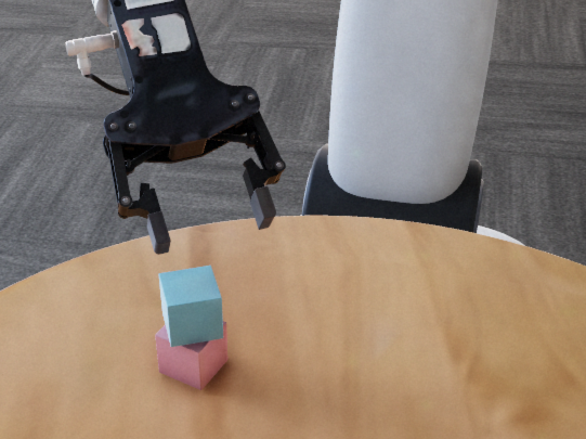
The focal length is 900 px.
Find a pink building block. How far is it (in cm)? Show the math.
Pixel: (172, 362)
Endpoints: (157, 358), (227, 354)
Size in the image = sqrt((227 - 157)^2 + (358 - 354)^2) = 70 px
Actual size ≈ 4.2 cm
Distance from the camera = focal length * actual size / size in the image = 900 * 4.2 / 70 = 54.0 cm
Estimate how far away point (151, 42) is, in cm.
51.0
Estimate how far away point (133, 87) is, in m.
0.51
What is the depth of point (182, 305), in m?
0.48
